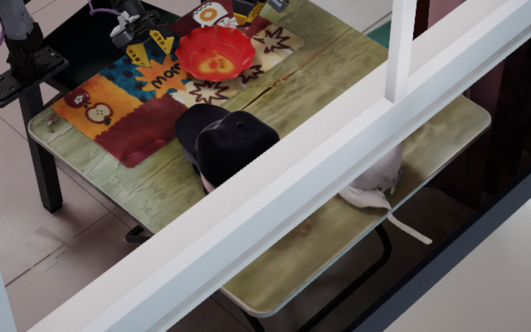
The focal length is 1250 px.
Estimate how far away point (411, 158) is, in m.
2.913
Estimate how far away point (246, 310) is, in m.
2.643
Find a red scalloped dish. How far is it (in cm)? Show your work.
Location: (203, 53)
Edges: (178, 47), (252, 59)
Span in pixels = sqrt((252 - 178)**2 + (59 - 47)**2) = 75 px
True span ~ 18.7 cm
Distance from the camera = focal length * true span / span in pixels = 1250 * 18.7 / 75 = 311.7 cm
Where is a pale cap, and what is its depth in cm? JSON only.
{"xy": [355, 192], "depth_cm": 279.5}
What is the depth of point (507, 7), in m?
2.434
